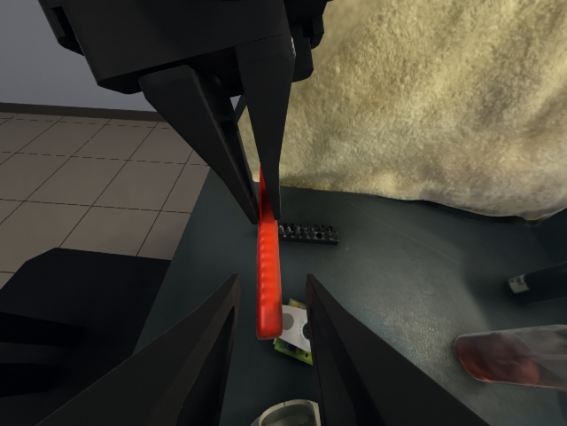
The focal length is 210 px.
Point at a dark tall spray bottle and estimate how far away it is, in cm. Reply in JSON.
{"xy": [551, 279], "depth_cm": 16.9}
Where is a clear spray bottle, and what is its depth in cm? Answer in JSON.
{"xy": [542, 355], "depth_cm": 11.4}
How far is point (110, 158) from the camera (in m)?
1.416
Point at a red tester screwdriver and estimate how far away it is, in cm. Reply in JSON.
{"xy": [269, 287], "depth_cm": 9.9}
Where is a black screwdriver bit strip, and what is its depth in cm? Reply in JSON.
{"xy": [299, 234], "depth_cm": 22.4}
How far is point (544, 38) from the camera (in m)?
0.149
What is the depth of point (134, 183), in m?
1.283
